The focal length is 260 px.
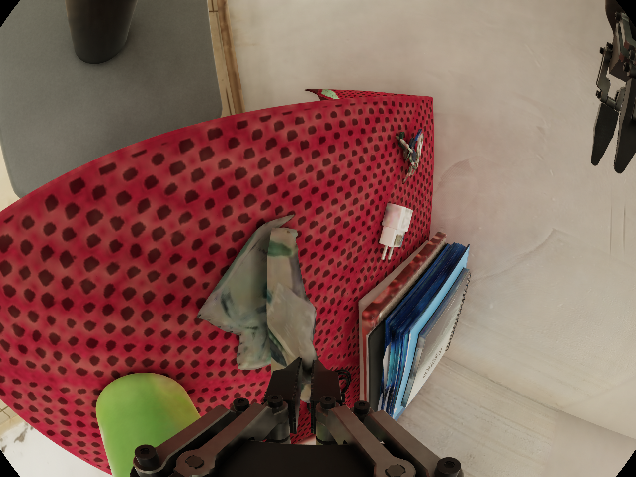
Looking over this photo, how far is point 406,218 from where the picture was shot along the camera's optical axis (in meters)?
0.306

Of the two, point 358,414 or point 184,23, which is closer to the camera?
point 358,414

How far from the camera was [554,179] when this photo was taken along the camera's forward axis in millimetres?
283

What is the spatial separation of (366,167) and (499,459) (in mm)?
673

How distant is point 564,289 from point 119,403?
2.007ft

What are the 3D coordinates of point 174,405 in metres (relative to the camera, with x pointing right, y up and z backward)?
(-0.094, -0.109, -0.130)

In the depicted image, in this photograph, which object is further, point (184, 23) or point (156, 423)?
point (184, 23)

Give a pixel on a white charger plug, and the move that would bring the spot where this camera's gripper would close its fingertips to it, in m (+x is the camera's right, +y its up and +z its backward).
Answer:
(399, 224), offset (0.101, 0.093, -0.141)

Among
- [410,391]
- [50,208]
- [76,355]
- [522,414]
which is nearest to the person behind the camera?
[50,208]

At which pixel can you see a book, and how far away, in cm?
[398, 282], 33.4 cm

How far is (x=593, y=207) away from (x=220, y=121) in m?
0.495

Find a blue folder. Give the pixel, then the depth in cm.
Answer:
[393,374], 33.6 cm

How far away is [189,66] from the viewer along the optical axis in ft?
1.587

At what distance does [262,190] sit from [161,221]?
0.245ft

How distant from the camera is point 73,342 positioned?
10.5 centimetres

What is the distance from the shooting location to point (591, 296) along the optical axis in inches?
10.90

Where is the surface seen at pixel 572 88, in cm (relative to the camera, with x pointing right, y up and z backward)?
(35.8, 21.2, -20.0)

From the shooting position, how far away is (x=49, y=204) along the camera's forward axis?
8.6cm

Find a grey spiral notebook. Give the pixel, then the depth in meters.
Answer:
[446,310], 0.335 meters

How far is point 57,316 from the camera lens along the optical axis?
0.097 metres

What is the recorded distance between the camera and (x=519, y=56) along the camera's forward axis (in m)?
0.238
